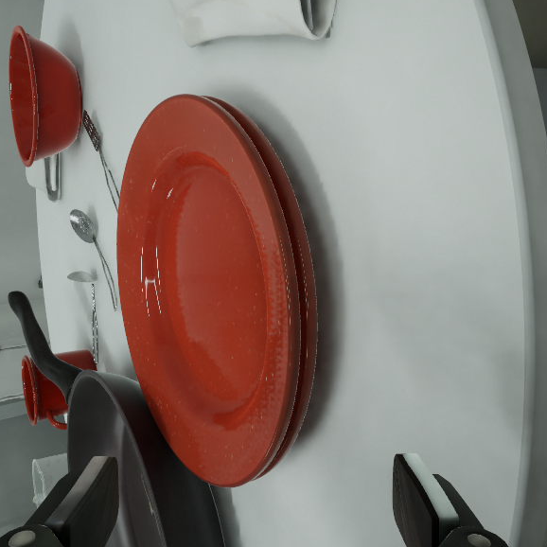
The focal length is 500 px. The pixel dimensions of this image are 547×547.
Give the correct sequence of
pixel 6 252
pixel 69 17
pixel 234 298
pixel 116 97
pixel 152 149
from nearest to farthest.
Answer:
pixel 234 298 < pixel 152 149 < pixel 116 97 < pixel 69 17 < pixel 6 252

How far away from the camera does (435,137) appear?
0.662 ft

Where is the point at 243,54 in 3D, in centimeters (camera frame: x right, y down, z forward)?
(-1.9, -13.7, 30.7)

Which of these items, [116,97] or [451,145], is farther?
[116,97]

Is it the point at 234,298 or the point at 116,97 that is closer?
the point at 234,298

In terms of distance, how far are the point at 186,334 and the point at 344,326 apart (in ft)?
0.55

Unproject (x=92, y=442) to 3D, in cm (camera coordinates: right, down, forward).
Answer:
(-21.2, 19.7, 58.4)

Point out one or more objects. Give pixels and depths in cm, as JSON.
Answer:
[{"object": "red plate", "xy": [231, 293], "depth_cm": 32.1}, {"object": "red bowl", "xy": [60, 118], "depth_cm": 57.5}, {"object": "small steel skimmer", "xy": [76, 213], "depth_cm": 60.4}]

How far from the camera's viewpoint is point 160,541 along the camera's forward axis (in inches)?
20.02

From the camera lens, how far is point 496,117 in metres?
0.18

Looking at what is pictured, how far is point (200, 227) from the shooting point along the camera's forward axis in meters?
0.35

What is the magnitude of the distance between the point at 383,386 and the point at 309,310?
0.165 feet

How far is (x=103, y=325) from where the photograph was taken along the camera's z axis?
24.42 inches

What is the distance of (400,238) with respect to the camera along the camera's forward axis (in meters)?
0.22

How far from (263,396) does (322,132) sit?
0.14 metres

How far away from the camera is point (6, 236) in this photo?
1466mm

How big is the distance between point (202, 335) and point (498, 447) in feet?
0.71

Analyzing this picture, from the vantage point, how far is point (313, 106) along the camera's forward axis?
26.0 cm
